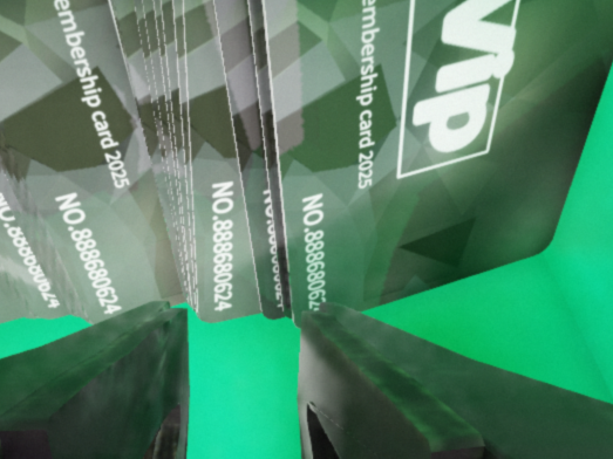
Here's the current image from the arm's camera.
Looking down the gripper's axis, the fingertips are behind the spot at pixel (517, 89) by 17mm.
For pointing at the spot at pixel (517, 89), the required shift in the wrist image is up.
